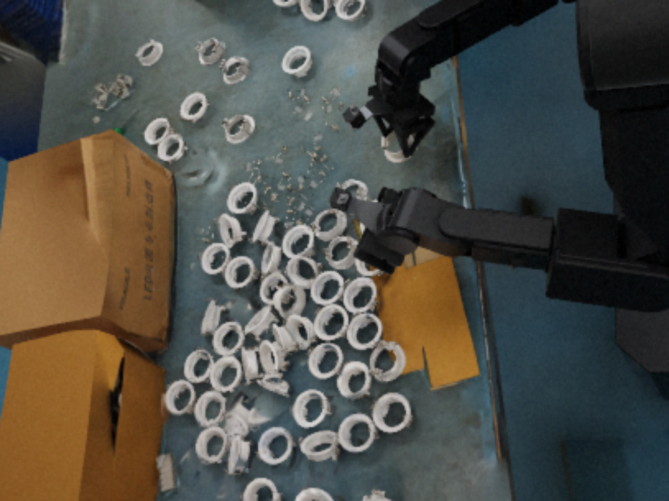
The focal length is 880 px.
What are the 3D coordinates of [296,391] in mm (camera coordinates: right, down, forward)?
(-62, 233, 1446)

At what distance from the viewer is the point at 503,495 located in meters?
1.230

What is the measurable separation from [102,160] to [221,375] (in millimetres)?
448

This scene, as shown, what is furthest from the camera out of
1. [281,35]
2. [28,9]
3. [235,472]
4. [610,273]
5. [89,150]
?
[28,9]

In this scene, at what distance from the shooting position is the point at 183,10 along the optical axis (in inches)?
77.13

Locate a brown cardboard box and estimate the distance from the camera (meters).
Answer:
[86, 194], 1.575 meters

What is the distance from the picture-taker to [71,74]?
205.2 centimetres

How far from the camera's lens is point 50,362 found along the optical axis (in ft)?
4.765

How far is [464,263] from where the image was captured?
140.0cm

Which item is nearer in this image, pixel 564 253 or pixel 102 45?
pixel 564 253

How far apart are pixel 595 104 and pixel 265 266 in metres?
0.757

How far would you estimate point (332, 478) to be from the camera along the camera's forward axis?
1.356 m

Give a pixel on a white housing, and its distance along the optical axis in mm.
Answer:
[171, 388], 1529 mm

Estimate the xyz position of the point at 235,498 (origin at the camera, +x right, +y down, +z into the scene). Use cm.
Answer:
(-16.0, 40.3, 141.9)

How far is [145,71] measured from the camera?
6.354ft

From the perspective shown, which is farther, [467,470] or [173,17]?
[173,17]

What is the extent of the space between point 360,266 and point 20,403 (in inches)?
23.90

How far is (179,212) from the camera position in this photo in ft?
5.655

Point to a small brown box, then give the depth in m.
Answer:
(69, 426), 1.382 m

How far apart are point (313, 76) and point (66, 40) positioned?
2.446ft
